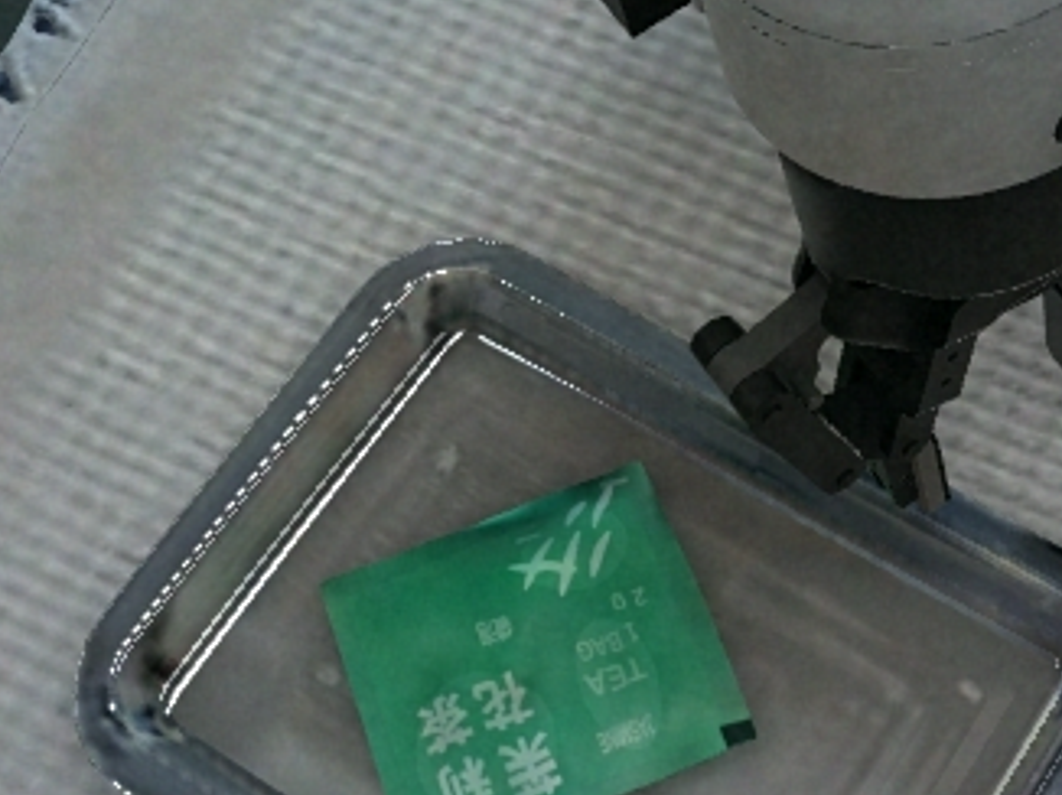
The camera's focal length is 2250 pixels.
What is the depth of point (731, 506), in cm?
64.5
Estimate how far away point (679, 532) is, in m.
0.642
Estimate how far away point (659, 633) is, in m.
0.623
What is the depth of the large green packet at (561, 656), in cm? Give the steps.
Physical size ≈ 10.0 cm
Opposite edges: (365, 731), (704, 602)
Size in the image = sqrt((704 - 365)^2 + (731 - 602)^2) = 363 px
Depth = focal length * physical size / size in the image = 2250 * 10.0 / 363 = 62.0 cm
